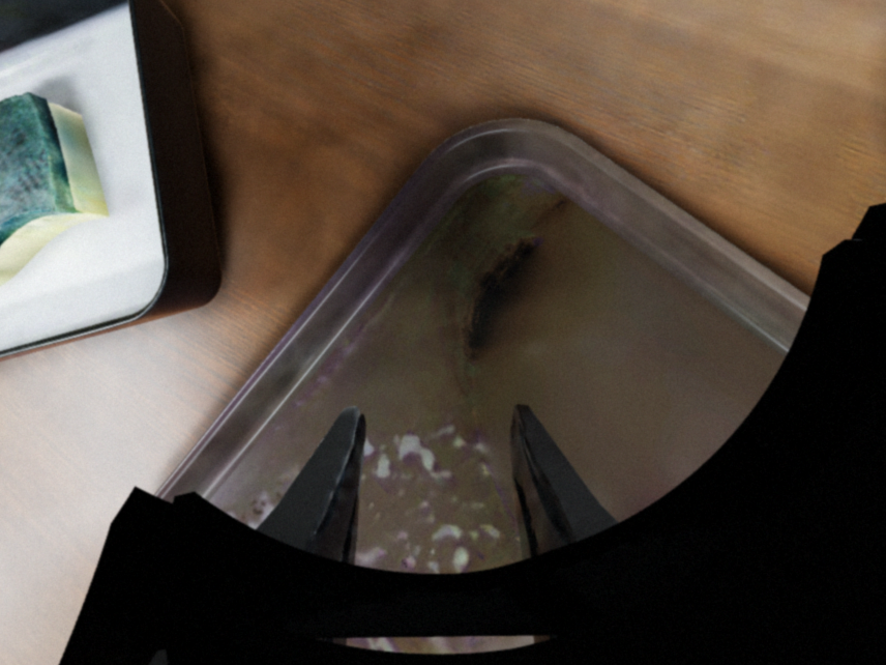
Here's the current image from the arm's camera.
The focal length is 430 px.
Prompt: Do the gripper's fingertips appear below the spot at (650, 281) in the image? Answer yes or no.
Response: Yes.

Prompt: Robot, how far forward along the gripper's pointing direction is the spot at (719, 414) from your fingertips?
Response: 3.8 cm.

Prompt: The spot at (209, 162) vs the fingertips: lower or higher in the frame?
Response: Higher.

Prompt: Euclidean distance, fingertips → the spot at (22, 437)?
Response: 27.5 cm.

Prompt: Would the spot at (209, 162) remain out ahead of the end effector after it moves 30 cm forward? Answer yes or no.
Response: No.

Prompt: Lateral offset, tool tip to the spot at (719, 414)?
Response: 11.0 cm right.

